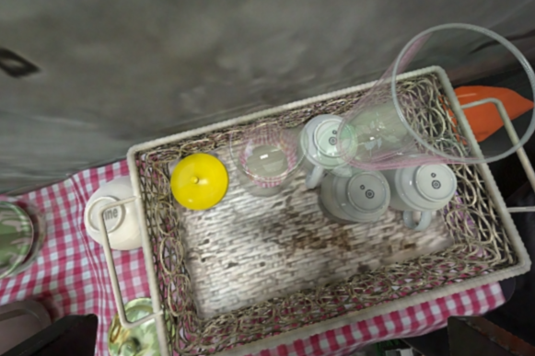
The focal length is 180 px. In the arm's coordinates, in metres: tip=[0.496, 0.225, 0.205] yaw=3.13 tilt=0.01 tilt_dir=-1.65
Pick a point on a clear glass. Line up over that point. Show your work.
Clear glass: pixel (471, 76)
Spot straight below the gripper: (265, 220)
Offset right in the picture ≈ 0.126 m
Offset up in the picture ≈ 0.110 m
Picture right, in the arm's axes = (cos(yaw), sin(yaw)) = (cos(3.13), sin(3.13)) = (-1.000, 0.012)
Picture up, in the arm's axes = (-sin(yaw), cos(yaw)) = (-0.012, -1.000)
Move = offset right × picture right + offset up × picture up = 0.126 × (-1.000, 0.012) + 0.110 × (-0.012, -1.000) = (-0.127, -0.108) m
New position = tip + move = (0.496, 0.225) + (-0.127, -0.108) = (0.369, 0.117) m
Distance to move = √((-0.127)² + (-0.108)²) = 0.167 m
Lined up before the move (within 0.02 m)? 0.167 ≥ 0.02, so no
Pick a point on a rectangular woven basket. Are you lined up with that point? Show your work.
Rectangular woven basket: pixel (287, 236)
Spot straight below the gripper: (265, 220)
Offset right in the picture ≈ 0.033 m
Offset up in the picture ≈ -0.024 m
Picture right, in the arm's axes = (cos(yaw), sin(yaw)) = (cos(3.13), sin(3.13)) = (-1.000, 0.012)
Picture up, in the arm's axes = (-sin(yaw), cos(yaw)) = (-0.012, -1.000)
Move = offset right × picture right + offset up × picture up = 0.033 × (-1.000, 0.012) + (-0.024) × (-0.012, -1.000) = (-0.033, 0.024) m
New position = tip + move = (0.496, 0.225) + (-0.033, 0.024) = (0.463, 0.249) m
Distance to move = √((-0.033)² + 0.024²) = 0.041 m
Lined up (within 0.02 m)? 0.041 ≥ 0.02, so no
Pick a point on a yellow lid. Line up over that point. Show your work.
Yellow lid: pixel (202, 170)
Spot straight below the gripper: (265, 220)
Offset right in the picture ≈ -0.091 m
Offset up in the picture ≈ 0.074 m
Picture right, in the arm's axes = (cos(yaw), sin(yaw)) = (cos(3.13), sin(3.13)) = (-1.000, 0.012)
Picture up, in the arm's axes = (-sin(yaw), cos(yaw)) = (-0.012, -1.000)
Move = offset right × picture right + offset up × picture up = -0.091 × (-1.000, 0.012) + 0.074 × (-0.012, -1.000) = (0.090, -0.075) m
New position = tip + move = (0.496, 0.225) + (0.090, -0.075) = (0.586, 0.150) m
Distance to move = √(0.090² + (-0.075)²) = 0.117 m
Lined up before the move (within 0.02 m)? 0.117 ≥ 0.02, so no
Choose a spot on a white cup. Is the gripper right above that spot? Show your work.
White cup: pixel (354, 195)
Spot straight below the gripper: (265, 220)
Offset right in the picture ≈ 0.111 m
Offset up in the picture ≈ 0.037 m
Picture right, in the arm's axes = (cos(yaw), sin(yaw)) = (cos(3.13), sin(3.13)) = (-1.000, 0.012)
Picture up, in the arm's axes = (-sin(yaw), cos(yaw)) = (-0.012, -1.000)
Move = offset right × picture right + offset up × picture up = 0.111 × (-1.000, 0.012) + 0.037 × (-0.012, -1.000) = (-0.111, -0.036) m
New position = tip + move = (0.496, 0.225) + (-0.111, -0.036) = (0.385, 0.189) m
Distance to move = √((-0.111)² + (-0.036)²) = 0.117 m
Lined up (within 0.02 m)? 0.117 ≥ 0.02, so no
